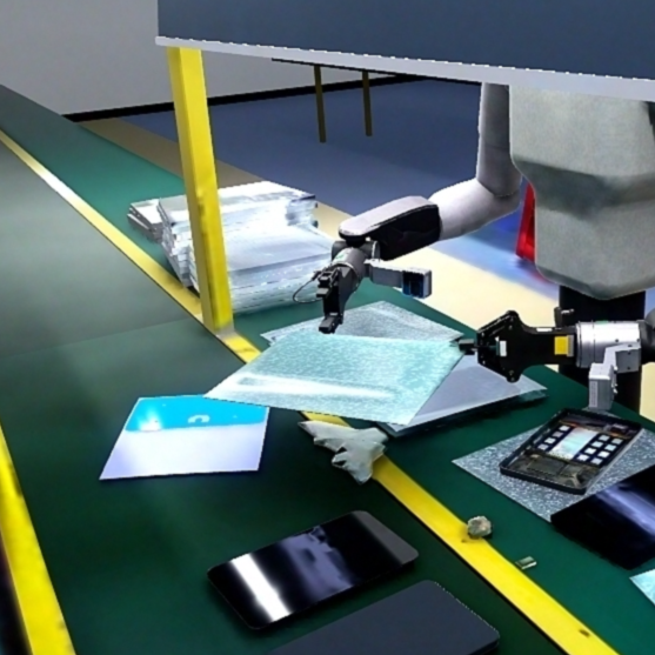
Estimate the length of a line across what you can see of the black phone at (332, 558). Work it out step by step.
True size ≈ 19.9 cm
Endpoints: (227, 601), (395, 533)
Apparent size = sqrt((395 - 227)^2 + (601 - 533)^2) = 181 px
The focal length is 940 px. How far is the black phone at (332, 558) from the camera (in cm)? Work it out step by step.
Distance from the camera = focal length * true size / apparent size = 940 * 19.9 / 181 = 103.3 cm
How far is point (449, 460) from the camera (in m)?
1.195
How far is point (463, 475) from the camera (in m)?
1.157
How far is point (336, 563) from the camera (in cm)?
98.1
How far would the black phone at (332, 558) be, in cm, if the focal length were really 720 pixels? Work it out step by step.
Distance from the camera = focal length * true size / apparent size = 720 * 19.9 / 181 = 79.2 cm
